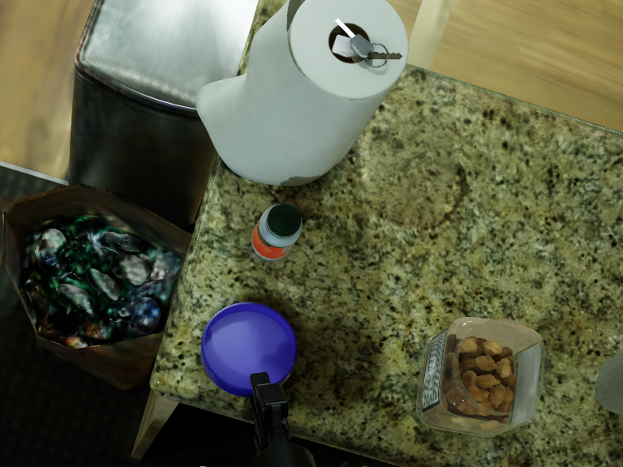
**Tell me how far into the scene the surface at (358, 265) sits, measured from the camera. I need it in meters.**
1.83

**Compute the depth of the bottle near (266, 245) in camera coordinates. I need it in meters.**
1.75

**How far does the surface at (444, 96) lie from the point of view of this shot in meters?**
1.90

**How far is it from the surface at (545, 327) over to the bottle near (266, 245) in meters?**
0.38

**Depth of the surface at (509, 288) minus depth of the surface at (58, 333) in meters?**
-0.66

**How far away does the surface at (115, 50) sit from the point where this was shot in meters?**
2.17

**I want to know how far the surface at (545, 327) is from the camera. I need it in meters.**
1.85

